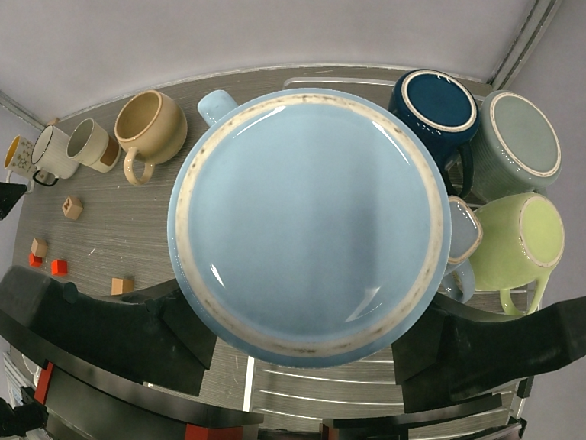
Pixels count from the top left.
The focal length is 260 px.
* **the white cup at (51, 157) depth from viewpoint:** 34.2 centimetres.
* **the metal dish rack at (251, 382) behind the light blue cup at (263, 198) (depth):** 12.4 centimetres.
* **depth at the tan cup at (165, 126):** 29.7 centimetres.
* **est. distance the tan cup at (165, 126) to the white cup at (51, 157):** 30.5 centimetres.
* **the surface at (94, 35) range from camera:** 29.5 centimetres.
